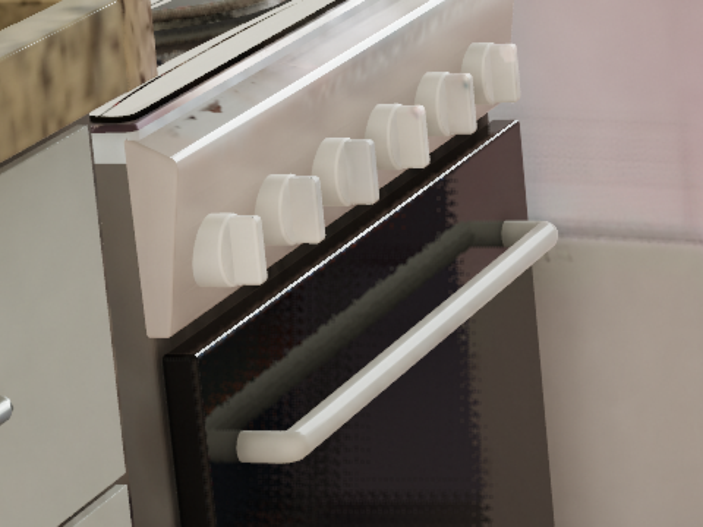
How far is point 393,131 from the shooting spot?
2039mm

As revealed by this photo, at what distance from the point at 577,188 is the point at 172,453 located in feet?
2.120

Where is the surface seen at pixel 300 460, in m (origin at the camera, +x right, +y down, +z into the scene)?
(-0.026, 0.101, 1.948)

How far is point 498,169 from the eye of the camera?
7.322 feet

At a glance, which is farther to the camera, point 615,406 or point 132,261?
point 615,406

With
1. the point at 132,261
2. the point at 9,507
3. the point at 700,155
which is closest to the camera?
the point at 9,507

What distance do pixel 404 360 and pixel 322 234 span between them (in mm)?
115

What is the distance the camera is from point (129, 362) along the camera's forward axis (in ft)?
6.021

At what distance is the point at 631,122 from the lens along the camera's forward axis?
7.899ft

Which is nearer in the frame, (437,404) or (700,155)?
(437,404)

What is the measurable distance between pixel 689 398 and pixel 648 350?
0.041 meters

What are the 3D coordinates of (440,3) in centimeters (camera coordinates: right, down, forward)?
(5.0, -14.6, 212.9)

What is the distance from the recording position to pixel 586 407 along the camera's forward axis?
2476mm

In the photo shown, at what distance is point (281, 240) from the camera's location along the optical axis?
6.248ft

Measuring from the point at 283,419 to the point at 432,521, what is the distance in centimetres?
22.8

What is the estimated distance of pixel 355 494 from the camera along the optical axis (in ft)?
6.624

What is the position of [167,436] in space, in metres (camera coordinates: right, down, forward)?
(-0.089, 0.084, 1.843)

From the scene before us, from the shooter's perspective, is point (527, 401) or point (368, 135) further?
point (527, 401)

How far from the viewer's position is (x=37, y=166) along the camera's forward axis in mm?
1607

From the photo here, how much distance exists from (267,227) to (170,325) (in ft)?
0.343

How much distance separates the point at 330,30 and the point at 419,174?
0.152 metres

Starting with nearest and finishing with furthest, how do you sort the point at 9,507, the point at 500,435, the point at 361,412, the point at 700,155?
1. the point at 9,507
2. the point at 361,412
3. the point at 500,435
4. the point at 700,155

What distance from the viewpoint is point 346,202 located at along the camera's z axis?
6.486 ft
